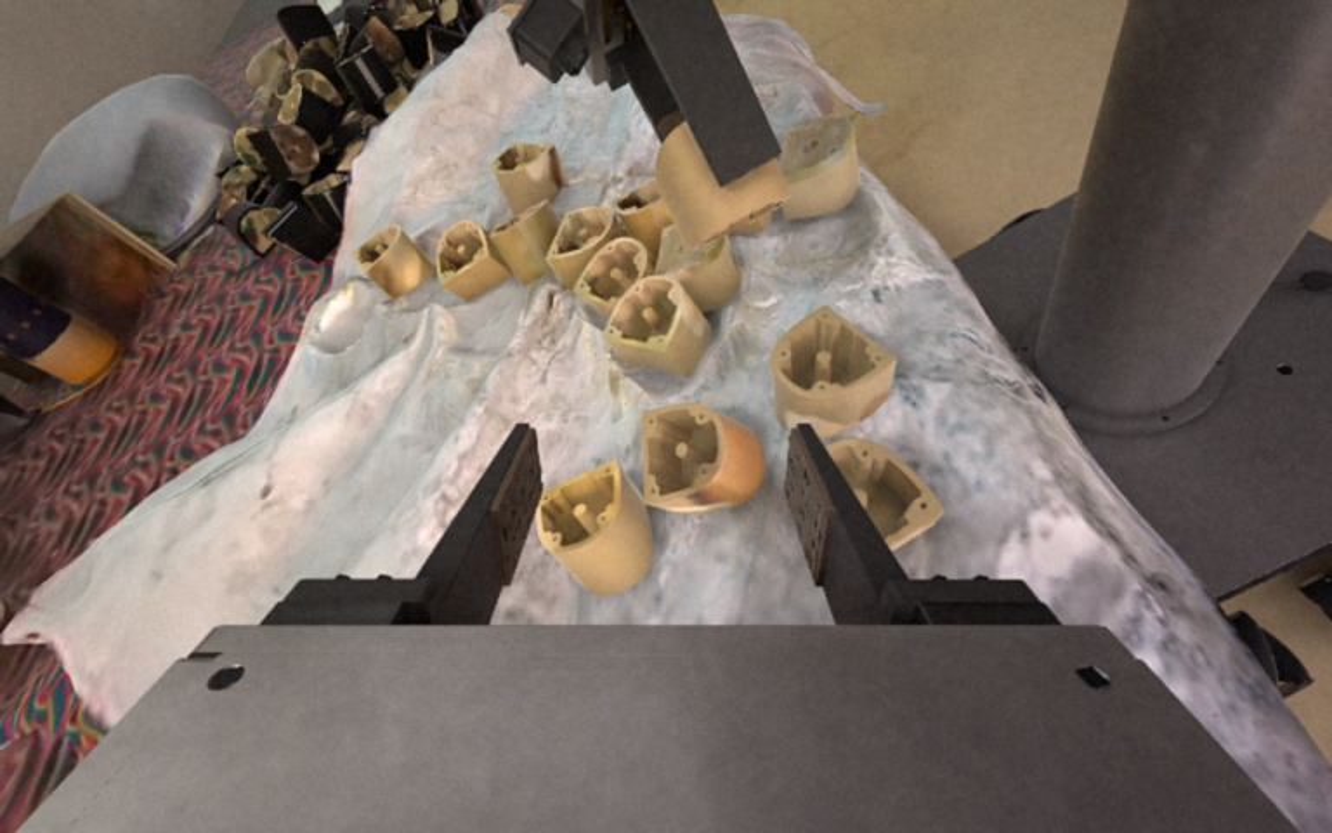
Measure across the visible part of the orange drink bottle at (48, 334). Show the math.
True size ≈ 6.3 cm
Edge pixels: (32, 364), (62, 310)
Size in the image = sqrt((62 - 32)^2 + (364 - 310)^2) = 62 px
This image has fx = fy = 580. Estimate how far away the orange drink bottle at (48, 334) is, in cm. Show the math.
Distance from the camera = focal length * true size / size in the image = 580 * 6.3 / 62 = 58.9 cm
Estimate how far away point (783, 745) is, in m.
0.07
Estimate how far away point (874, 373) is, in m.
0.25
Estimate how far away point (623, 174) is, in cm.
45.8
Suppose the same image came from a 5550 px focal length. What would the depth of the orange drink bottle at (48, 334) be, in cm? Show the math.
Distance from the camera = focal length * true size / size in the image = 5550 * 6.3 / 62 = 564.0 cm
